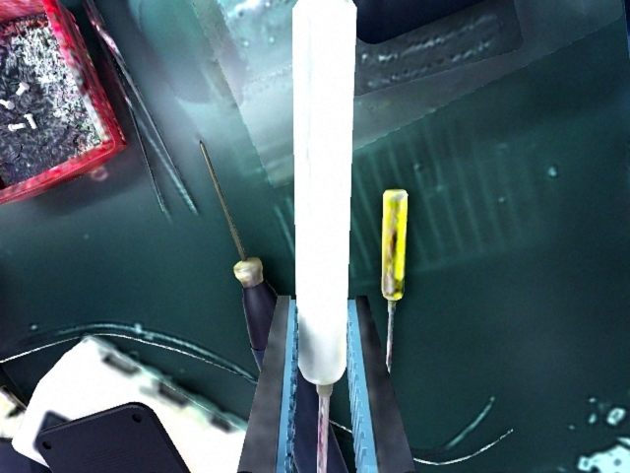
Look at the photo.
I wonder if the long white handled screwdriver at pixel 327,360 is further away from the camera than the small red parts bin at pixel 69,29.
no

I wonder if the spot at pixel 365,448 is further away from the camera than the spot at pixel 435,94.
no

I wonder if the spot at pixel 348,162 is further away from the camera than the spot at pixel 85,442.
no

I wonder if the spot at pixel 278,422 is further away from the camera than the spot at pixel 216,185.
no

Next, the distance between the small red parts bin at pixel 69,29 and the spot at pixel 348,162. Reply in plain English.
Measured point to point, the small red parts bin at pixel 69,29 and the spot at pixel 348,162 are 20.7 cm apart.

